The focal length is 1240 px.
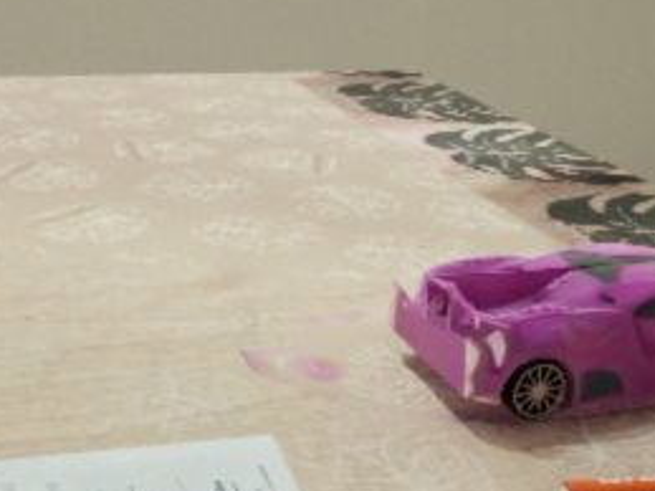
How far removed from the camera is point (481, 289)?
1.779ft

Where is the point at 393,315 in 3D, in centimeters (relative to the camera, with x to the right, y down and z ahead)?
(3.1, 3.3, 57.6)

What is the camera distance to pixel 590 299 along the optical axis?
53.1cm

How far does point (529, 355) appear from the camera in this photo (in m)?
0.51

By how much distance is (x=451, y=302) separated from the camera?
51.4 centimetres

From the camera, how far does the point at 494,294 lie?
545 mm

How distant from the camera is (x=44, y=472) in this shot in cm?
46.1

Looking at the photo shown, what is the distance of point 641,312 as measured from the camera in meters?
0.53

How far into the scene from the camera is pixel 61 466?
1.525 feet

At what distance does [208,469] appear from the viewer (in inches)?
18.37
